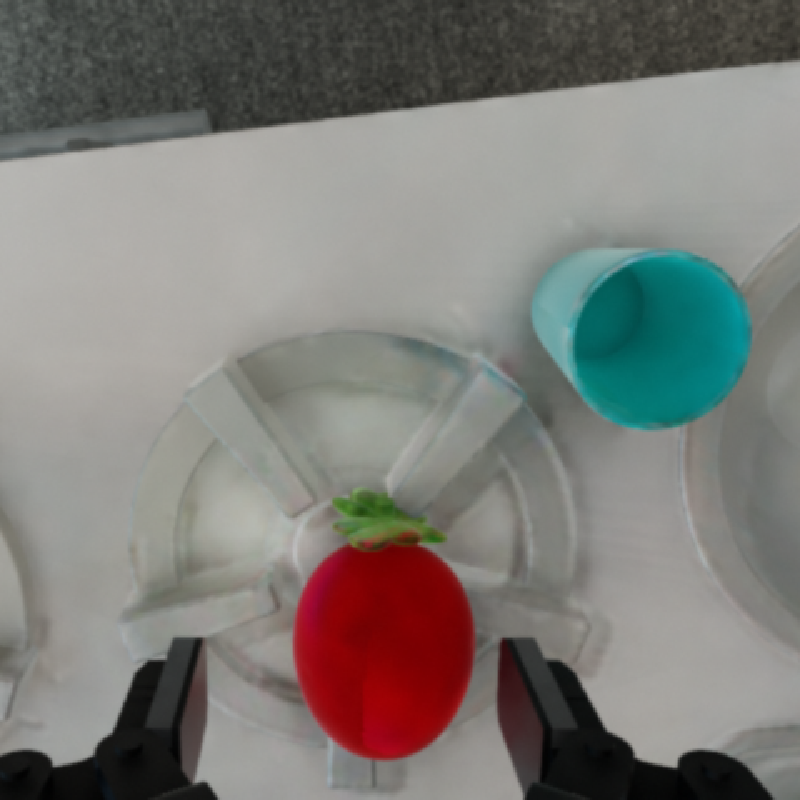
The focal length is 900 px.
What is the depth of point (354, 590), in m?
0.22
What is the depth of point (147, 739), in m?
0.16
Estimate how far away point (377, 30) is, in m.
0.70
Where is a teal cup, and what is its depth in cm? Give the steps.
Position in the image: (664, 354)
Edge pixels: (540, 339), (751, 339)
Apparent span = 751 - 540 = 211 px
True span ≈ 4.9 cm
Distance = focal length * true span / apparent span = 900 * 4.9 / 211 = 20.9 cm
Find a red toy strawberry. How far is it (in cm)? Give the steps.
Position in the image: (380, 672)
Edge pixels: (299, 600), (474, 657)
Apparent span = sqrt((474 - 299)^2 + (657 - 600)^2) = 184 px
True span ≈ 4.6 cm
Distance = focal length * true span / apparent span = 900 * 4.6 / 184 = 22.5 cm
